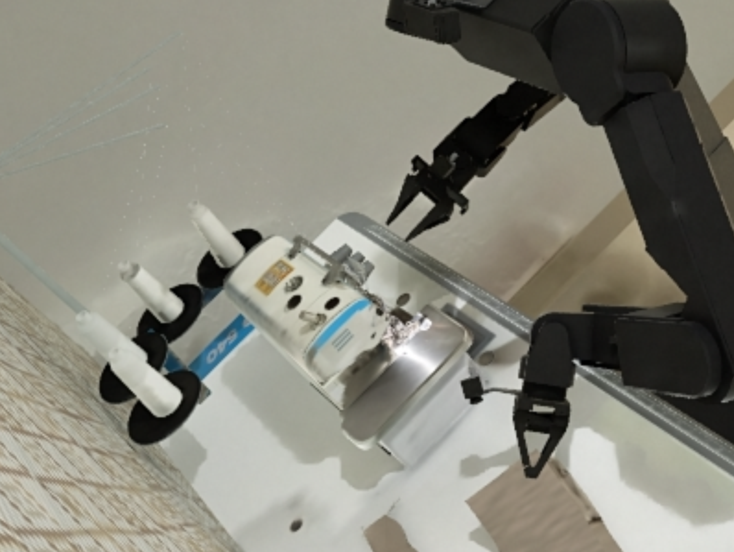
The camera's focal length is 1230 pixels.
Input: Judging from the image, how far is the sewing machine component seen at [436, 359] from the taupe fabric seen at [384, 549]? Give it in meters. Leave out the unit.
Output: 0.27
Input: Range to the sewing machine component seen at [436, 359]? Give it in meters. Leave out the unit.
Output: 1.71
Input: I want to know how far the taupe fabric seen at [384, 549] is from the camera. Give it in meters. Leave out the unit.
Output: 1.67
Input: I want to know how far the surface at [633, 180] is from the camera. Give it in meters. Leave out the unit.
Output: 1.34
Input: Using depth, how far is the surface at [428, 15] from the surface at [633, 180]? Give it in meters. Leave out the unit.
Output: 0.32
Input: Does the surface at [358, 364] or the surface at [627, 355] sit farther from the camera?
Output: surface at [358, 364]
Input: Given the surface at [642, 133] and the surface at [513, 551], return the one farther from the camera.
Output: surface at [513, 551]
